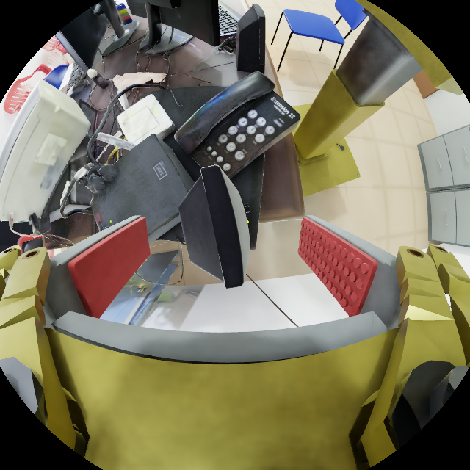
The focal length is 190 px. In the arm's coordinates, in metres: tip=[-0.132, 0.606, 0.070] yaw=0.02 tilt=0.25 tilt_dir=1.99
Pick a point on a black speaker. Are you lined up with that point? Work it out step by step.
Black speaker: pixel (228, 227)
Spot straight below the gripper: (226, 227)
Error right in the image ≈ 0.002 m
Error up in the image ≈ 0.000 m
Image right, in the arm's axes = (cos(yaw), sin(yaw)) = (cos(0.02), sin(0.02)) = (1.000, 0.020)
Image up, in the arm's axes = (-sin(yaw), cos(yaw)) = (-0.020, 1.000)
Move = error right × image right + error up × image up = 0.002 × (1.000, 0.020) + 0.000 × (-0.020, 1.000) = (0.002, 0.000) m
Target = tip + move = (-0.132, 0.606) + (0.002, 0.000) = (-0.130, 0.606) m
Length of the move = √(0.002² + 0.000²) = 0.002 m
Lined up (within 0.02 m)? 0.002 < 0.02, so yes
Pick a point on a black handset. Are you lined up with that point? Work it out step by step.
Black handset: pixel (191, 139)
Spot straight below the gripper: (226, 227)
Error right in the image ≈ -0.076 m
Error up in the image ≈ 0.142 m
Image right, in the arm's axes = (cos(yaw), sin(yaw)) = (cos(0.02), sin(0.02)) = (1.000, 0.020)
Image up, in the arm's axes = (-sin(yaw), cos(yaw)) = (-0.020, 1.000)
Move = error right × image right + error up × image up = -0.076 × (1.000, 0.020) + 0.142 × (-0.020, 1.000) = (-0.079, 0.140) m
Target = tip + move = (-0.132, 0.606) + (-0.079, 0.140) = (-0.211, 0.746) m
Length of the move = √((-0.079)² + 0.140²) = 0.161 m
Lined up (within 0.02 m)? 0.161 ≥ 0.02, so no
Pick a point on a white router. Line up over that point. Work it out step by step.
White router: pixel (146, 115)
Spot straight below the gripper: (226, 227)
Error right in the image ≈ -0.183 m
Error up in the image ≈ 0.223 m
Image right, in the arm's axes = (cos(yaw), sin(yaw)) = (cos(0.02), sin(0.02)) = (1.000, 0.020)
Image up, in the arm's axes = (-sin(yaw), cos(yaw)) = (-0.020, 1.000)
Move = error right × image right + error up × image up = -0.183 × (1.000, 0.020) + 0.223 × (-0.020, 1.000) = (-0.187, 0.219) m
Target = tip + move = (-0.132, 0.606) + (-0.187, 0.219) = (-0.319, 0.825) m
Length of the move = √((-0.187)² + 0.219²) = 0.288 m
Lined up before moving (within 0.02 m)? 0.288 ≥ 0.02, so no
